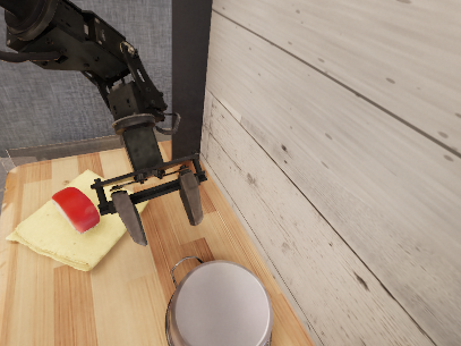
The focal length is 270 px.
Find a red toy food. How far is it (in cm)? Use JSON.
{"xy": [84, 221], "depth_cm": 27.4}
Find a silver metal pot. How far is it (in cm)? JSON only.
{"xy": [220, 317], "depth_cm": 21.8}
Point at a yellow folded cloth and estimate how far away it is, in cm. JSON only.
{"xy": [66, 244], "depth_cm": 27.1}
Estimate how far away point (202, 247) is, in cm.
29.9
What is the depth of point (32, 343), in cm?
21.4
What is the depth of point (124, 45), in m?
0.24
